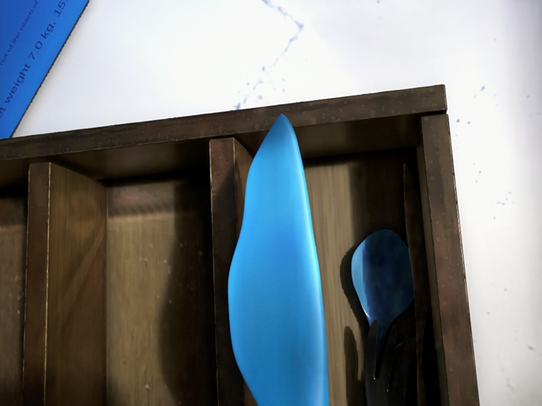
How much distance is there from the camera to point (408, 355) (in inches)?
7.69

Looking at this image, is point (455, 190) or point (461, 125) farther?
point (461, 125)

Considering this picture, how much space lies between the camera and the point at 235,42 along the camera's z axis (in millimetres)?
253

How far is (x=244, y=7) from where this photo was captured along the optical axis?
25.5 cm

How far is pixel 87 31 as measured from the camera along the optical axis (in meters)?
0.27

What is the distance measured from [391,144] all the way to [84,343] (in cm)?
14.0

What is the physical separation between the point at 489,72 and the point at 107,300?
181 mm

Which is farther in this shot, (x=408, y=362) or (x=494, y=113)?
(x=494, y=113)

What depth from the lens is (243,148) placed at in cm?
20.5

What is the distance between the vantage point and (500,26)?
0.23m

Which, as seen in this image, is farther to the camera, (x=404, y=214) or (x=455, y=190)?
(x=404, y=214)

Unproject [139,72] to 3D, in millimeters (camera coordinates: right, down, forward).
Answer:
(-60, -60, 261)

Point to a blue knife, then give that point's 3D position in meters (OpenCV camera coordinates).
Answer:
(275,187), at (0.001, -0.004, 0.156)

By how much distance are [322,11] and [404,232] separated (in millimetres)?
103

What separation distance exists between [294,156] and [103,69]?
0.15m

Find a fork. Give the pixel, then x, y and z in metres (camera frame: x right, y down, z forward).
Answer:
(386, 398), at (0.040, 0.067, 0.197)

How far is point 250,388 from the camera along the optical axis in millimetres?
149

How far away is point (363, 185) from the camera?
0.733 ft

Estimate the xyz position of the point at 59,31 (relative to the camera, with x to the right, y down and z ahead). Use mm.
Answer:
(-97, -78, 261)
